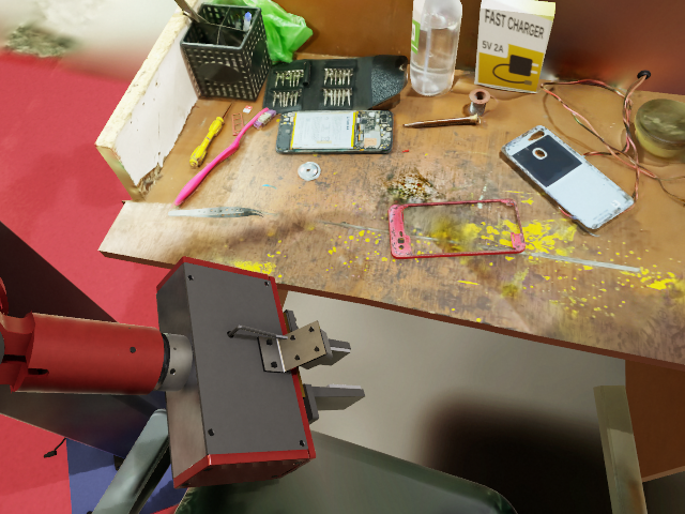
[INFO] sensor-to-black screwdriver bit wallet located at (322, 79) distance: 76.6 cm
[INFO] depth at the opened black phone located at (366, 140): 69.8 cm
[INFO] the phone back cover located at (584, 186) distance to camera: 63.8 cm
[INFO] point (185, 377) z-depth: 33.7 cm
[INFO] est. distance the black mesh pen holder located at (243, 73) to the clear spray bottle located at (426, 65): 24.7 cm
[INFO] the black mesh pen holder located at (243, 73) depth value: 71.4 cm
